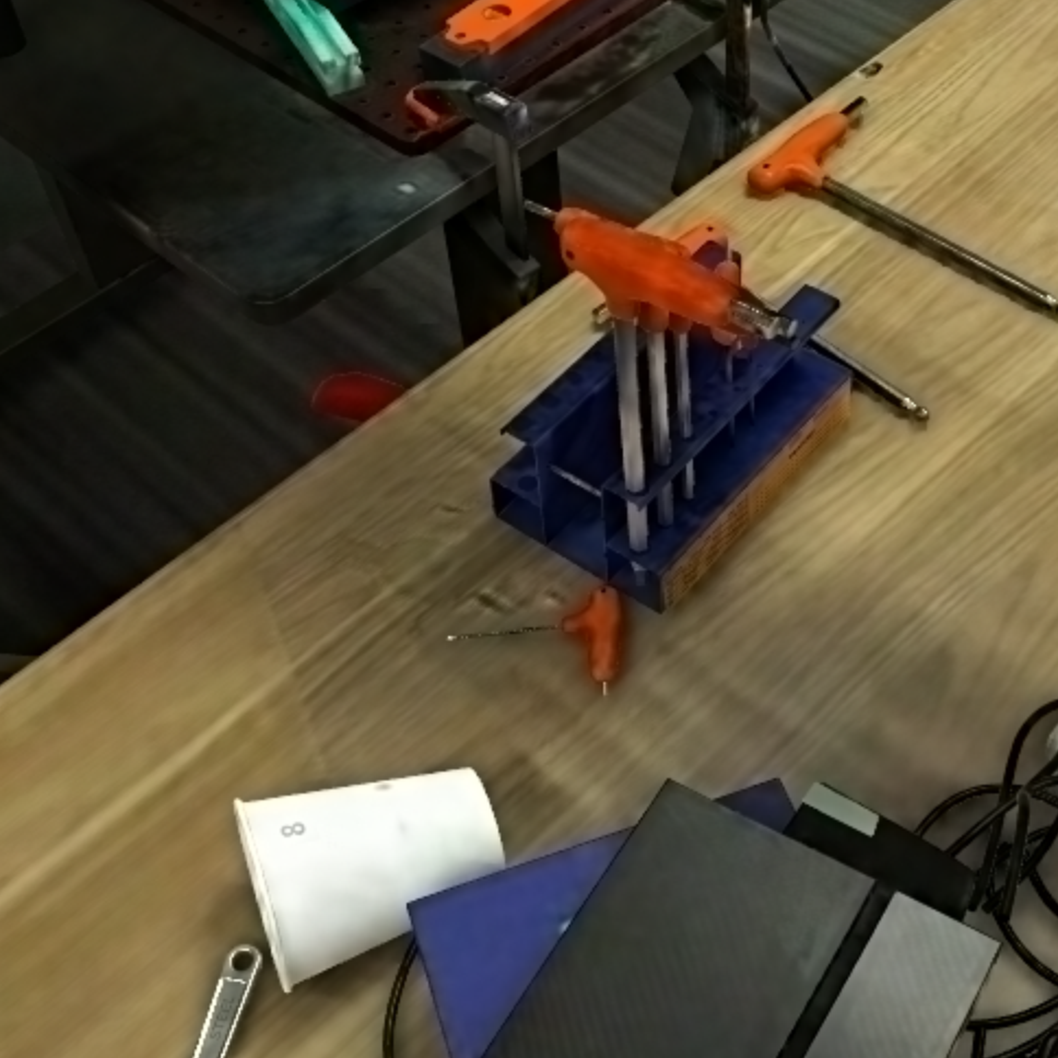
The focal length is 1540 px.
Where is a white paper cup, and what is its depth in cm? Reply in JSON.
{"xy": [324, 864], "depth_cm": 67.1}
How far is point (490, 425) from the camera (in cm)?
94.0
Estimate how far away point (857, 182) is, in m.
1.07
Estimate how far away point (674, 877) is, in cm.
61.4
